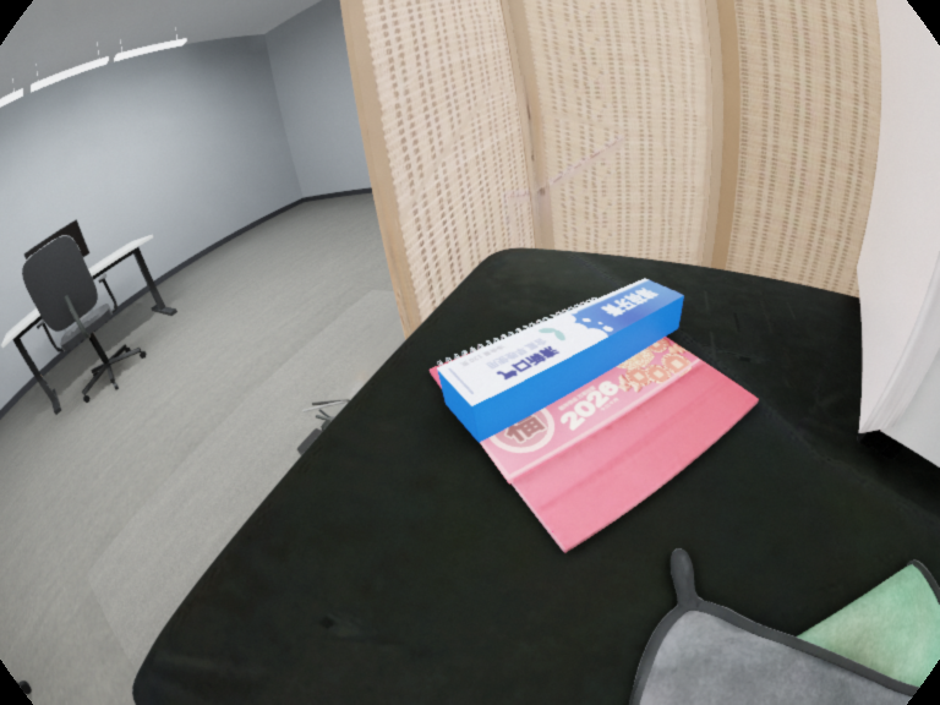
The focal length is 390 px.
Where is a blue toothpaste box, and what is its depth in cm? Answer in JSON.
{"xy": [496, 388], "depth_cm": 25.7}
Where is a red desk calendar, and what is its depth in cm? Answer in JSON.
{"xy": [623, 421], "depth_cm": 26.9}
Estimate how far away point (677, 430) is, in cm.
25.2
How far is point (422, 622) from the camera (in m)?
0.18
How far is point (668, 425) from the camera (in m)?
0.26
